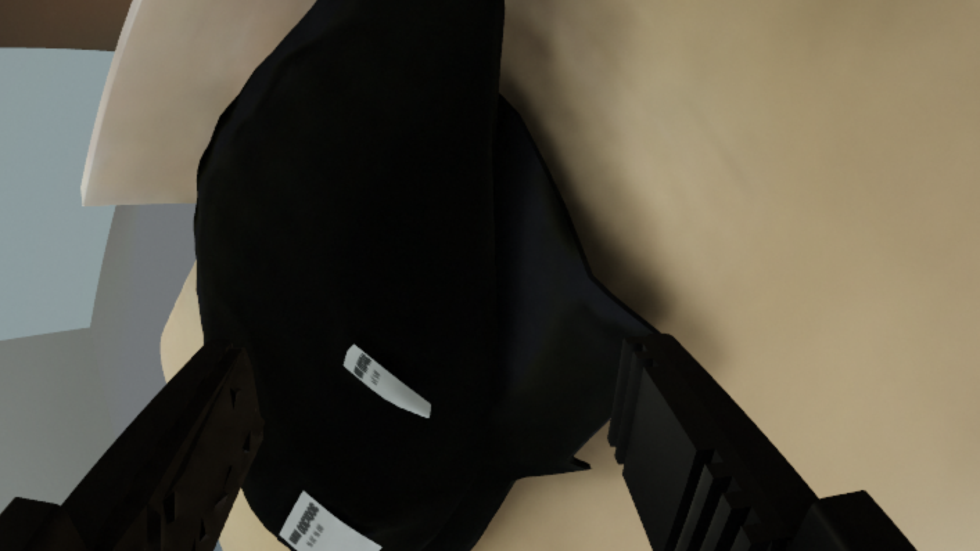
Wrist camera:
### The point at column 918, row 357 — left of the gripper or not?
no

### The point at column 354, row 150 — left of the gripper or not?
yes

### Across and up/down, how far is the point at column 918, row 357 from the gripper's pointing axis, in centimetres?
You'd move 15 cm to the right and 2 cm down.

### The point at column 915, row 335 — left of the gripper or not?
no

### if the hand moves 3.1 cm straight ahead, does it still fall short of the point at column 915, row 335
yes

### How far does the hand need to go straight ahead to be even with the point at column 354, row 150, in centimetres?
About 14 cm along the axis.

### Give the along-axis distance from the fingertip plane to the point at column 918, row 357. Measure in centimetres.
5 cm along the approach axis.

